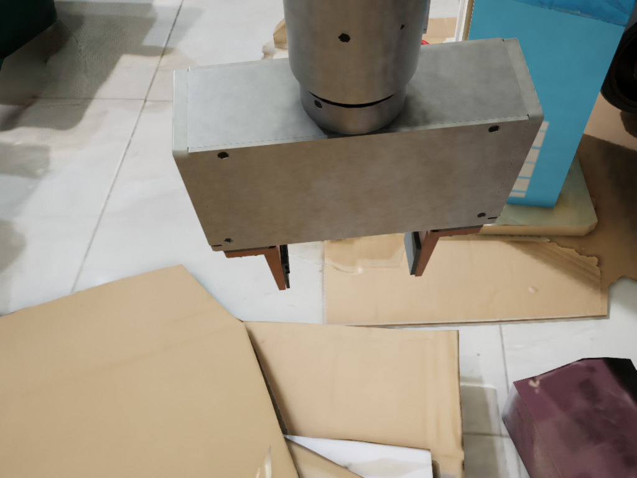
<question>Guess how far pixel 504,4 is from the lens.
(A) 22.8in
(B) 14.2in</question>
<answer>(A)</answer>
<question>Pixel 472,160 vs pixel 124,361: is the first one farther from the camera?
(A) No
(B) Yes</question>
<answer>(A)</answer>
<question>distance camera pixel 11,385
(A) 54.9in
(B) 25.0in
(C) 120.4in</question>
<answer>(B)</answer>
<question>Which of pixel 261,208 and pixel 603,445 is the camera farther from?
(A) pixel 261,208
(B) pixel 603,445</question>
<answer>(B)</answer>
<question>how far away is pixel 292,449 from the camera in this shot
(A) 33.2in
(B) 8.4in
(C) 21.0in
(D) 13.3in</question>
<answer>(C)</answer>
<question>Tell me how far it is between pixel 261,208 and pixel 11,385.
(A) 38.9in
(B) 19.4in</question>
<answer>(B)</answer>
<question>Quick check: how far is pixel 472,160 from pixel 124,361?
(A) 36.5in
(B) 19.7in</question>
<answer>(B)</answer>
